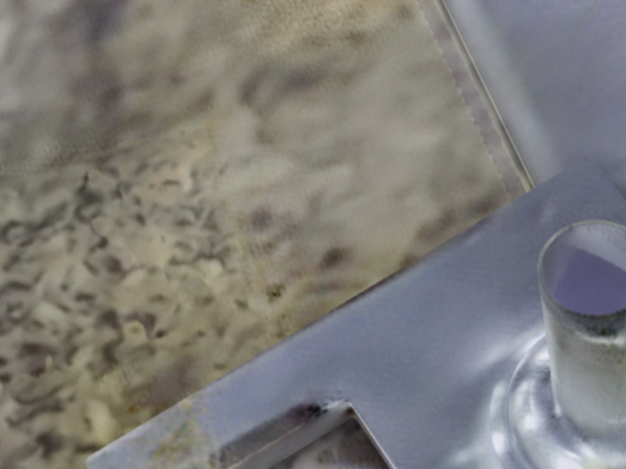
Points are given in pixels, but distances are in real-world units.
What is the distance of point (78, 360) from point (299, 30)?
226 millimetres

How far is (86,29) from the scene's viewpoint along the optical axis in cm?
99.0

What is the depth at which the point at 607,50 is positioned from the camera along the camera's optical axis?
0.904 metres

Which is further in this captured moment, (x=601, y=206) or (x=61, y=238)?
(x=61, y=238)

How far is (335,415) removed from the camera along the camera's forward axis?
0.816 m

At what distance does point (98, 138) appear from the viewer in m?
0.949

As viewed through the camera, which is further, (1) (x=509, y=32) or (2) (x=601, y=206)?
(1) (x=509, y=32)

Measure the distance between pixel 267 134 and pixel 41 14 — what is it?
16.7 centimetres

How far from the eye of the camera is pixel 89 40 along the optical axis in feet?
3.232

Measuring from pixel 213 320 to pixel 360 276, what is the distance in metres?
0.078

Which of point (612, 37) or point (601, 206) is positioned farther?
point (612, 37)

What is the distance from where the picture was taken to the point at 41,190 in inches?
36.88

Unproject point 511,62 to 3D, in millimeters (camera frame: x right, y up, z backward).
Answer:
(104, 90, -910)

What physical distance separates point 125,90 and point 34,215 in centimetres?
9.0

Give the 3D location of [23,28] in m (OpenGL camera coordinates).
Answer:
(-0.167, 0.119, -0.998)

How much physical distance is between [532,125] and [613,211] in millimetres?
76

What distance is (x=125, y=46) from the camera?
97.9 cm

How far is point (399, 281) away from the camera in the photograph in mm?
834

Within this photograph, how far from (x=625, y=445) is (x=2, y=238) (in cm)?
36.0

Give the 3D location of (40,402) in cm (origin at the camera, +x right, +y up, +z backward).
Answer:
(-13.7, -8.4, -87.0)

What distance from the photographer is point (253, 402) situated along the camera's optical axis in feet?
2.670
